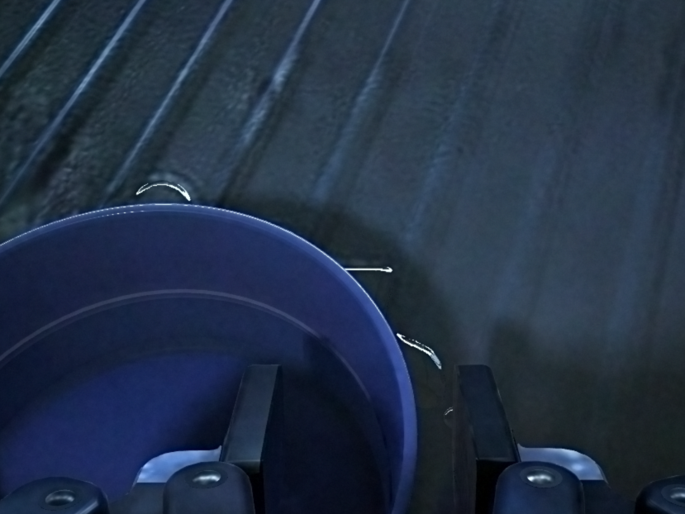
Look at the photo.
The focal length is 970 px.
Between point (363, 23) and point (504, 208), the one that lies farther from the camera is point (363, 23).
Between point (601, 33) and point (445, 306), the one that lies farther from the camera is point (601, 33).
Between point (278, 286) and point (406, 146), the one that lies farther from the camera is point (406, 146).
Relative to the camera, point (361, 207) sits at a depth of 10.4 inches.
